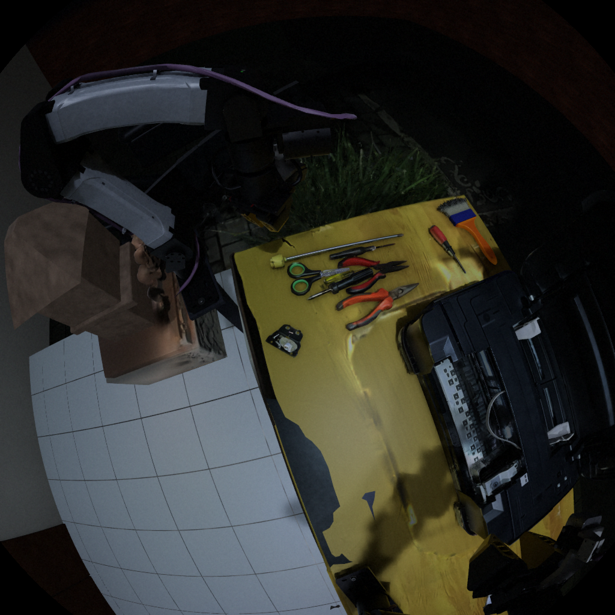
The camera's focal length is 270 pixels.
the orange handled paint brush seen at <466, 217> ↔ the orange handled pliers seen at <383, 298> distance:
32.8 cm
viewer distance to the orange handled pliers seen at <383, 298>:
49.5 cm
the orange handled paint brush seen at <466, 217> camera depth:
55.1 cm
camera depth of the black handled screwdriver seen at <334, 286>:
49.6 cm
